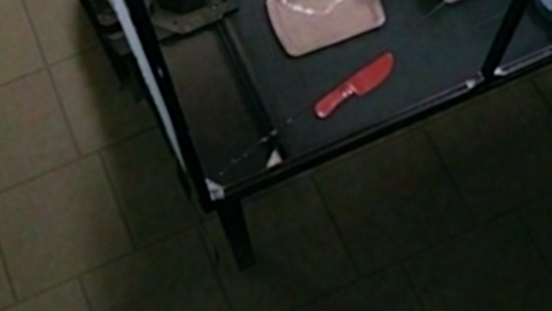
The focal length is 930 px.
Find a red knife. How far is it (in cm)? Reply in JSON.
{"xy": [383, 67], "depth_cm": 187.5}
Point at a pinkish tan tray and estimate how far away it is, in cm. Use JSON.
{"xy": [311, 3], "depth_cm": 194.8}
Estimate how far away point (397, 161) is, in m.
2.575
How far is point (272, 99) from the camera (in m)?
1.869
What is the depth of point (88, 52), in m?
2.786
